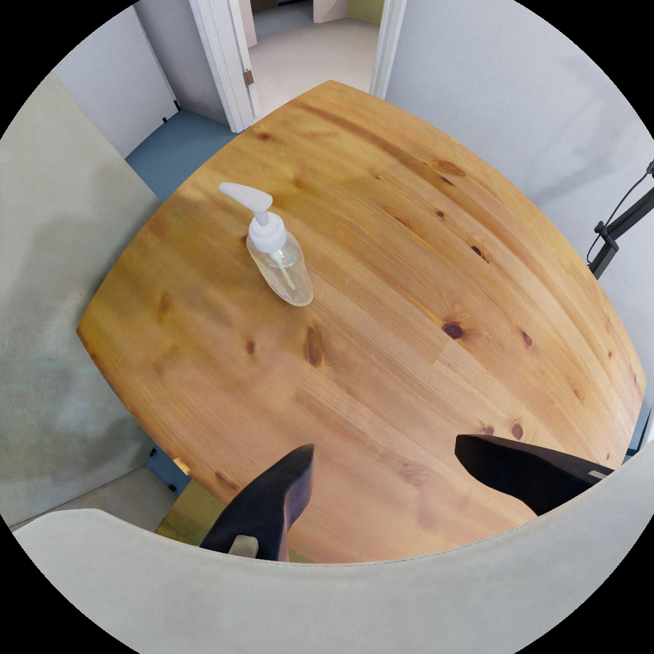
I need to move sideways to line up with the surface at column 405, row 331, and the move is 7 cm to the right.
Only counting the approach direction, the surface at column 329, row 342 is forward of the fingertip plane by 18 cm.
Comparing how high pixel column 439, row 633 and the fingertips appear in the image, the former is lower.
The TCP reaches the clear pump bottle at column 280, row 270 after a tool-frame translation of 7 cm to the left, 12 cm up and 7 cm forward.
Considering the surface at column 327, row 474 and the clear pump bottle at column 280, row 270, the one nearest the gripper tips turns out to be the clear pump bottle at column 280, row 270.
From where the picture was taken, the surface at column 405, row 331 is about 32 cm away.
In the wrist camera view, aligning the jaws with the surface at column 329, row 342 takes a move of 3 cm to the left and 7 cm up.
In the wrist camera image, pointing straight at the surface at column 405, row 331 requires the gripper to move up.
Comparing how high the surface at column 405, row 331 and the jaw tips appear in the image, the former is higher.
